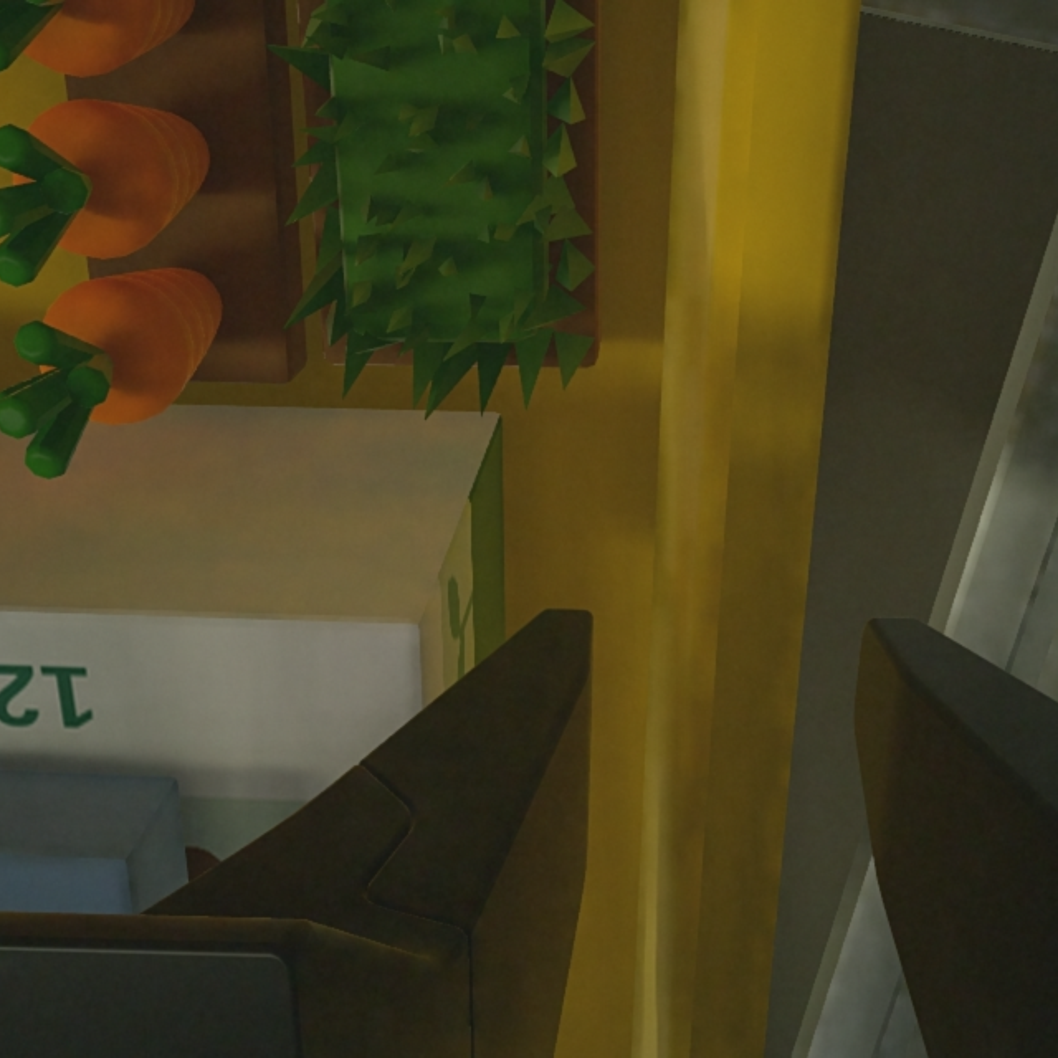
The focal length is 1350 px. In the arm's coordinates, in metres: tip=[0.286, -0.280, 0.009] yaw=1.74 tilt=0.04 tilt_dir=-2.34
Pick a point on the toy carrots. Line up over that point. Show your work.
Toy carrots: at (212, 134)
Where the gripper would land: (701, 455)
Gap right in the image ≈ -0.053 m
Gap up in the image ≈ 0.038 m
Image right, in the arm's axes = (cos(yaw), sin(yaw)) = (cos(1.74), sin(1.74)) = (-0.168, 0.986)
Image up, in the arm's axes = (-sin(yaw), cos(yaw)) = (-0.986, -0.168)
Move = gap right × image right + gap up × image up = -0.053 × (-0.168, 0.986) + 0.038 × (-0.986, -0.168) = (-0.029, -0.059) m
New position = tip + move = (0.286, -0.280) + (-0.029, -0.059) = (0.257, -0.339) m
Length of the move = √((-0.029)² + (-0.059)²) = 0.066 m
Lined up to begin with (within 0.02 m)? 0.066 ≥ 0.02, so no
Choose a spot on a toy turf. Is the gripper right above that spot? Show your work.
Toy turf: at (430, 227)
Where the gripper would land: (701, 455)
Gap right in the image ≈ -0.028 m
Gap up in the image ≈ 0.031 m
Image right, in the arm's axes = (cos(yaw), sin(yaw)) = (cos(1.74), sin(1.74)) = (-0.168, 0.986)
Image up, in the arm's axes = (-sin(yaw), cos(yaw)) = (-0.986, -0.168)
Move = gap right × image right + gap up × image up = -0.028 × (-0.168, 0.986) + 0.031 × (-0.986, -0.168) = (-0.026, -0.033) m
New position = tip + move = (0.286, -0.280) + (-0.026, -0.033) = (0.260, -0.313) m
Length of the move = √((-0.026)² + (-0.033)²) = 0.042 m
Lined up (within 0.02 m)? 0.042 ≥ 0.02, so no
